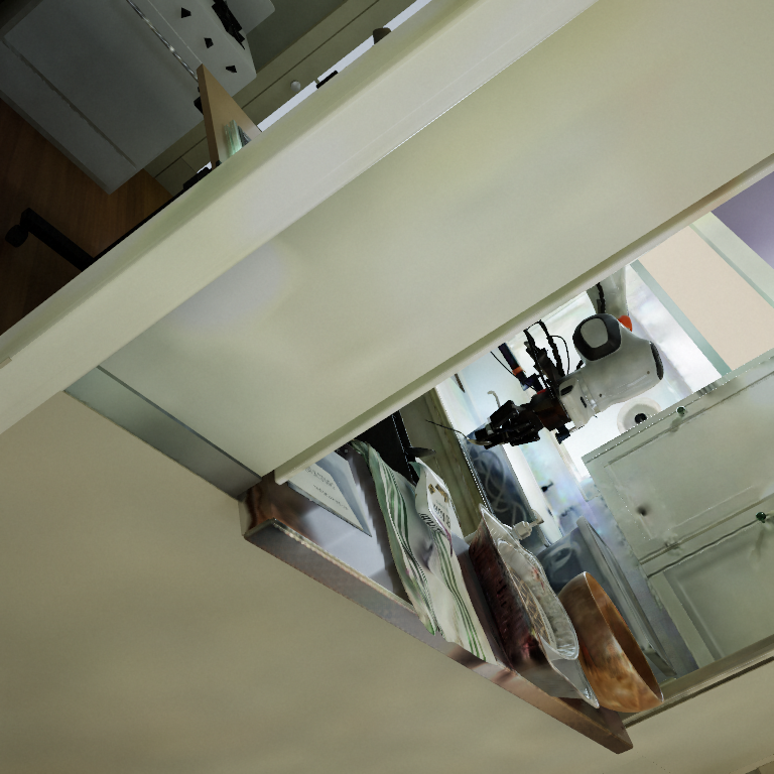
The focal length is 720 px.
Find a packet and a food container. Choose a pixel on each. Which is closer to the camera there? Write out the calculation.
Packet: pixel (425, 499), depth: about 104.9 cm
Food container: pixel (493, 587), depth: about 119.7 cm
Comparison: 104.9 < 119.7
Answer: packet
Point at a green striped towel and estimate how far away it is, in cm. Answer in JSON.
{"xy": [453, 616], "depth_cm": 99.2}
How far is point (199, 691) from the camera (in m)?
1.04
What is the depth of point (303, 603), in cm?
93.9
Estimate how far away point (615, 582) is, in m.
2.02
